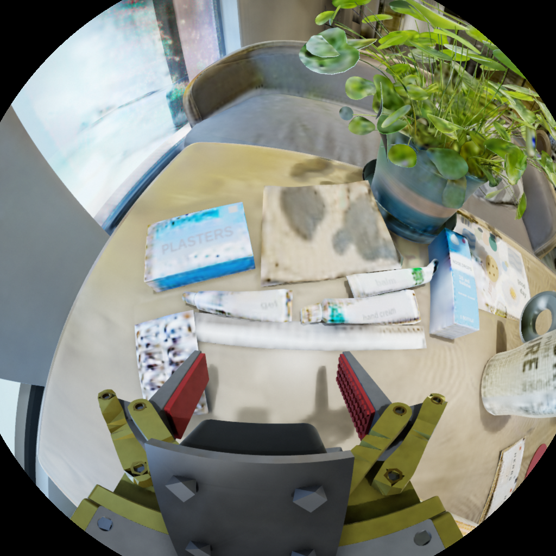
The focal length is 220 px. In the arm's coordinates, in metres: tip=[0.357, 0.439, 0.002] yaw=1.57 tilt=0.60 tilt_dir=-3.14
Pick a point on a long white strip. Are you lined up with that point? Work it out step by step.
Long white strip: pixel (262, 339)
Going straight down, the gripper lands at: (273, 362)
Gap right in the picture ≈ -0.009 m
Gap up in the picture ≈ 0.020 m
Picture right, in the arm's axes = (cos(yaw), sin(yaw)) = (cos(1.57), sin(1.57)) = (0.001, 1.000)
Picture up, in the arm's axes = (-sin(yaw), cos(yaw)) = (-1.000, 0.001)
Move = gap right * picture right + gap up * picture up = -0.009 * (0.001, 1.000) + 0.020 * (-1.000, 0.001) = (-0.020, -0.009) m
Target = tip + move = (0.357, 0.439) + (-0.020, -0.009) = (0.337, 0.430) m
Length of the move = sqrt((-0.020)^2 + (-0.009)^2) = 0.022 m
Lined up (within 0.02 m)? 0.022 >= 0.02, so no
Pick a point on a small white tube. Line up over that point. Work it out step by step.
Small white tube: pixel (275, 308)
Going straight down, the gripper lands at: (273, 362)
Gap right in the picture ≈ 0.001 m
Gap up in the picture ≈ 0.048 m
Picture right, in the arm's axes = (cos(yaw), sin(yaw)) = (cos(1.57), sin(1.57)) = (0.001, 1.000)
Picture up, in the arm's axes = (-sin(yaw), cos(yaw)) = (-1.000, 0.001)
Move = gap right * picture right + gap up * picture up = 0.001 * (0.001, 1.000) + 0.048 * (-1.000, 0.001) = (-0.048, 0.001) m
Target = tip + move = (0.357, 0.439) + (-0.048, 0.001) = (0.309, 0.440) m
Length of the move = sqrt((-0.048)^2 + 0.001^2) = 0.048 m
Lined up already (within 0.02 m)? 0.048 >= 0.02, so no
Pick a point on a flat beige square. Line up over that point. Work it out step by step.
Flat beige square: pixel (338, 245)
Going straight down, the gripper lands at: (273, 362)
Gap right in the picture ≈ 0.066 m
Gap up in the picture ≈ 0.113 m
Picture right, in the arm's axes = (cos(yaw), sin(yaw)) = (cos(1.57), sin(1.57)) = (0.001, 1.000)
Picture up, in the arm's axes = (-sin(yaw), cos(yaw)) = (-1.000, 0.001)
Move = gap right * picture right + gap up * picture up = 0.066 * (0.001, 1.000) + 0.113 * (-1.000, 0.001) = (-0.113, 0.066) m
Target = tip + move = (0.357, 0.439) + (-0.113, 0.066) = (0.244, 0.505) m
Length of the move = sqrt((-0.113)^2 + 0.066^2) = 0.131 m
Lined up already (within 0.02 m)? 0.131 >= 0.02, so no
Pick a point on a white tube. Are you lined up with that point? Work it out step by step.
White tube: pixel (410, 277)
Going straight down, the gripper lands at: (273, 362)
Gap right in the picture ≈ 0.142 m
Gap up in the picture ≈ 0.075 m
Picture right, in the arm's axes = (cos(yaw), sin(yaw)) = (cos(1.57), sin(1.57)) = (0.001, 1.000)
Picture up, in the arm's axes = (-sin(yaw), cos(yaw)) = (-1.000, 0.001)
Move = gap right * picture right + gap up * picture up = 0.142 * (0.001, 1.000) + 0.075 * (-1.000, 0.001) = (-0.075, 0.142) m
Target = tip + move = (0.357, 0.439) + (-0.075, 0.142) = (0.282, 0.581) m
Length of the move = sqrt((-0.075)^2 + 0.142^2) = 0.161 m
Lined up (within 0.02 m)? 0.161 >= 0.02, so no
